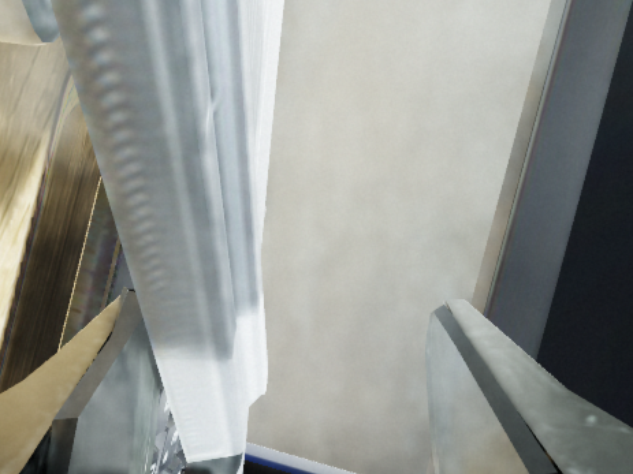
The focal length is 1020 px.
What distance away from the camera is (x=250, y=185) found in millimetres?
115

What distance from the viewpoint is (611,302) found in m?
0.283

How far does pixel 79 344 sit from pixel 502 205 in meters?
0.183

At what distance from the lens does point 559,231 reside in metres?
0.278

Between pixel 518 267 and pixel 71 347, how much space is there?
7.09 inches

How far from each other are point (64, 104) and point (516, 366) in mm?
149

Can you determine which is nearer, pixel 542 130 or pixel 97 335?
pixel 97 335

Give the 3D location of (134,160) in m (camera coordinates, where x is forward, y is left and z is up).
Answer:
(0.091, 0.016, 0.007)

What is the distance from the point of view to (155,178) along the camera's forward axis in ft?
0.309

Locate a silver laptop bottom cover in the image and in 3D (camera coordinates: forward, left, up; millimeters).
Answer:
(186, 111), at (86, 11, 11)

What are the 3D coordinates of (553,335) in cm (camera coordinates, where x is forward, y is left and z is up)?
(28.2, -6.3, -2.6)

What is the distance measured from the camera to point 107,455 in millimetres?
108

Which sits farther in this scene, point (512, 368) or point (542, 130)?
point (542, 130)

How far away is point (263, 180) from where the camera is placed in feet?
0.614

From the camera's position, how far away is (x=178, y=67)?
81 millimetres

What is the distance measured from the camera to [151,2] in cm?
7.4
